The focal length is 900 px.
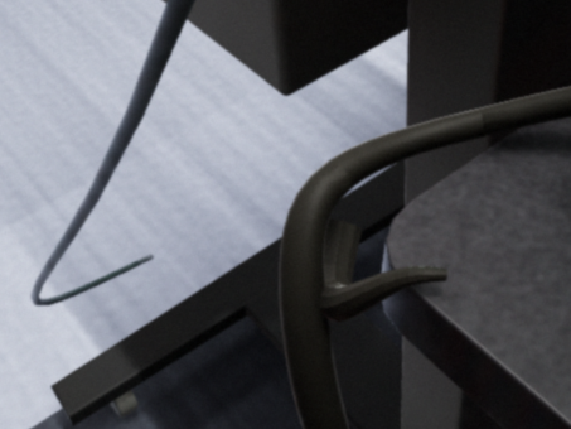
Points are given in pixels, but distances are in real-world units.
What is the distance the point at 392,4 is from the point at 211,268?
79.2cm

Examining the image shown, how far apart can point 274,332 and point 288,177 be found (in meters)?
0.37

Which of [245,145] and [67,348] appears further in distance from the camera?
[245,145]

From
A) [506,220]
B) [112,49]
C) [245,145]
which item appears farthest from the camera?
[112,49]

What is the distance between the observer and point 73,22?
178.4 cm

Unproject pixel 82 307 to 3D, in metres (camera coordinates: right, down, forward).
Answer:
(-0.292, 0.133, 1.294)

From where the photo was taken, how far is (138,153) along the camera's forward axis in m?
1.51

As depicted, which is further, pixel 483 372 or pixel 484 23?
pixel 484 23

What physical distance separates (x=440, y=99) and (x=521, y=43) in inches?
3.05

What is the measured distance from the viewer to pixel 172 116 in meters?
1.56

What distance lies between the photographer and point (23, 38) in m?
1.76

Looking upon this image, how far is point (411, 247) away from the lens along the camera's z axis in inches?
8.70

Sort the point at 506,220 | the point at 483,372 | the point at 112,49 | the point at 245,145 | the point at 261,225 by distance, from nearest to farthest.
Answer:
the point at 483,372
the point at 506,220
the point at 261,225
the point at 245,145
the point at 112,49

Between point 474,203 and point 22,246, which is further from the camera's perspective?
point 22,246

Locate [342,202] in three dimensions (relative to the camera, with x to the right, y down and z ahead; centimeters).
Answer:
(8.0, -1.7, 127.3)

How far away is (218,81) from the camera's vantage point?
1618 millimetres

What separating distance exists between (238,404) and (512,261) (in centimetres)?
98.5

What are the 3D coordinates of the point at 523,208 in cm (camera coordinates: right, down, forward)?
(6.0, -0.1, 22.6)

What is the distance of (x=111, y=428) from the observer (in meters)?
1.16

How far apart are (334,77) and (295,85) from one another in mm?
1045

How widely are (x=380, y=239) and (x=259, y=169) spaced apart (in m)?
0.24

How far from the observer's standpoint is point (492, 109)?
236 mm

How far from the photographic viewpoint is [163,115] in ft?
5.14
